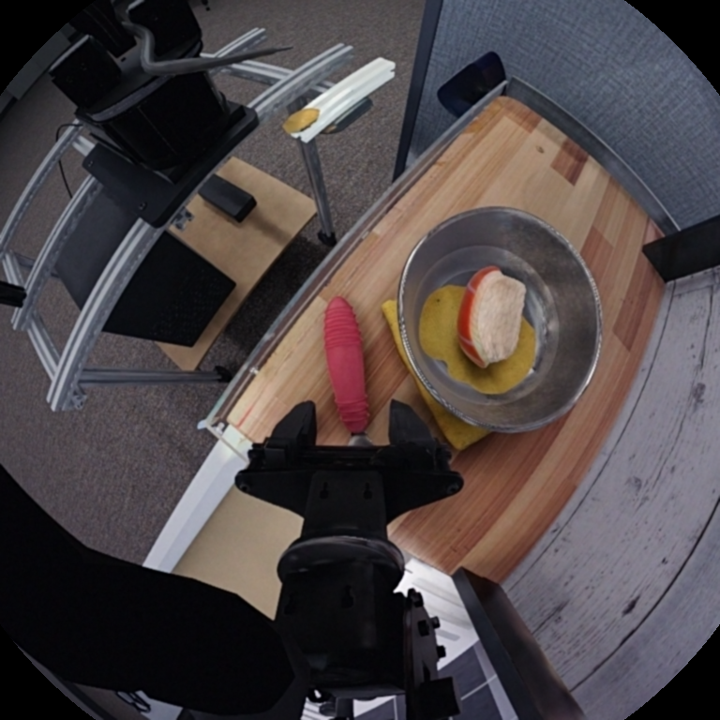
what's the side-to-side gap from the fingers to the spoon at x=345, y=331
Answer: left: 0.4 centimeters
How far does the point at x=431, y=345 sit to either side of the jaws?
Answer: right: 4.7 centimeters
Estimate the distance from the fingertips to the point at x=52, y=356.
Answer: about 34.3 centimeters
